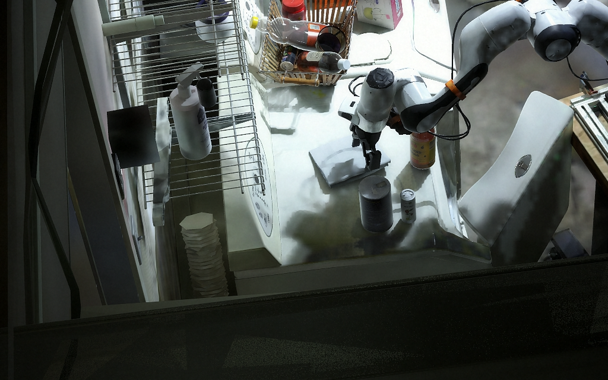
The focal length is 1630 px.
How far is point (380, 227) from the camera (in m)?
4.29
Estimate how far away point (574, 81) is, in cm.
590.5
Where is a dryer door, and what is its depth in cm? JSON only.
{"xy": [518, 177], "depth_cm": 447.0}
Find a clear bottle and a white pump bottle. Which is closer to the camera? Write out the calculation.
Clear bottle: at (295, 38), depth ≈ 468.9 cm
White pump bottle: at (186, 113), depth ≈ 397.4 cm
Comparison: 397.4 < 468.9
Answer: white pump bottle
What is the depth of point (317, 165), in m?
4.48
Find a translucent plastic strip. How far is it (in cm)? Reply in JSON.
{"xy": [165, 141], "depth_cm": 412.4}
